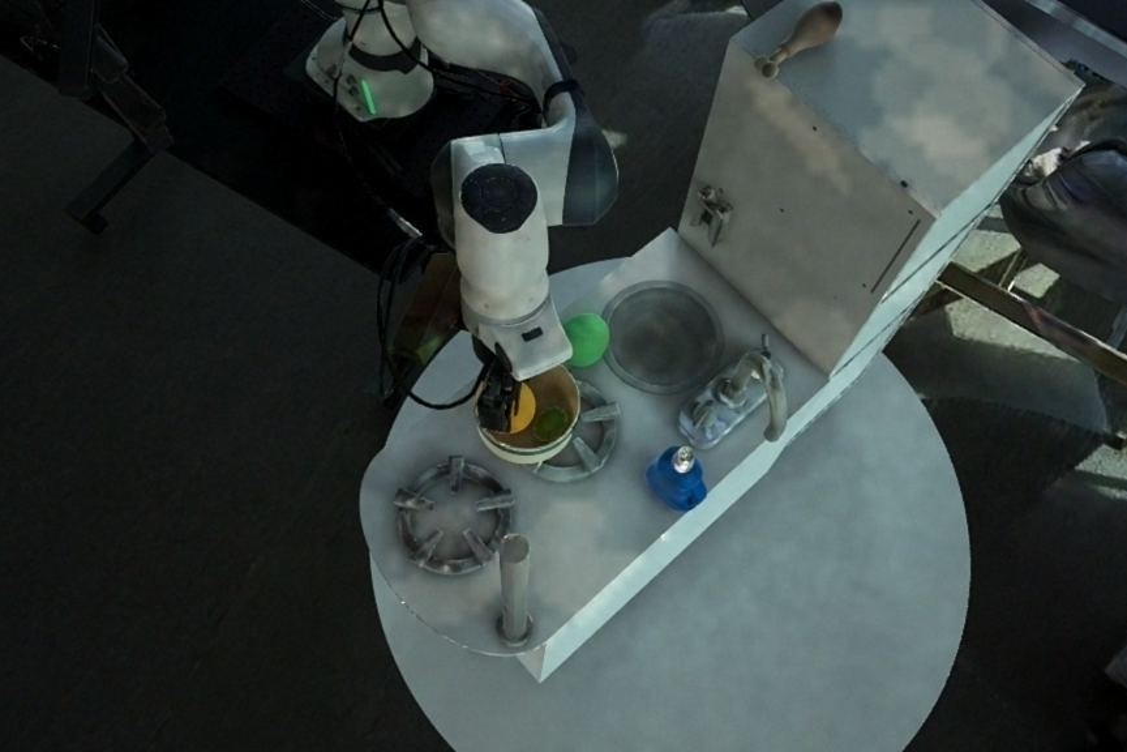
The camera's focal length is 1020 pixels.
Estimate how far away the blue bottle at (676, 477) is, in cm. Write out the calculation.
Actual size ≈ 7.3 cm
Edges: (657, 458), (701, 502)
Apparent size = √((701 − 657)² + (502 − 458)²) = 62 px
Depth = focal length × actual size ÷ apparent size = 1020 × 7.3 ÷ 62 = 120.1 cm
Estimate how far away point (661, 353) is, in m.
1.379
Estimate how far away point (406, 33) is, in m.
1.629
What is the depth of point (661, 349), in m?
1.382
